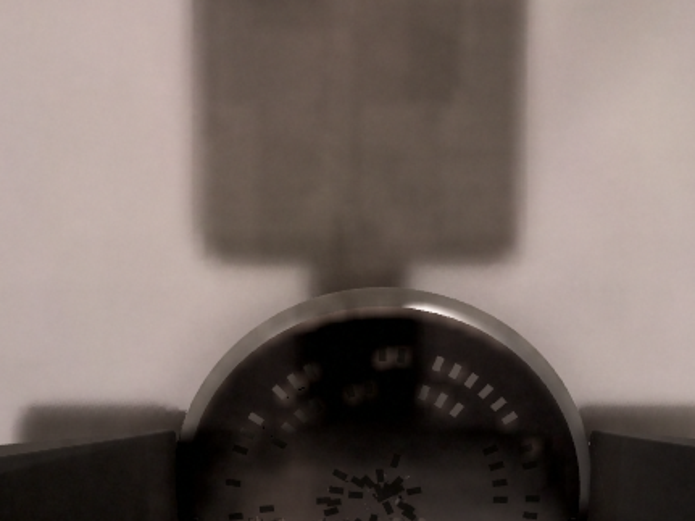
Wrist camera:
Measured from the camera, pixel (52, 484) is 8.5 cm away.
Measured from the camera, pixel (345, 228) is 14.7 cm away.
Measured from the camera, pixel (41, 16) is 14.1 cm away.
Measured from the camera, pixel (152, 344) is 15.2 cm away.
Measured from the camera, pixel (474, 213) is 14.5 cm away.
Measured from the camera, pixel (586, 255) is 14.6 cm away.
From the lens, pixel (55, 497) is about 8.6 cm away.
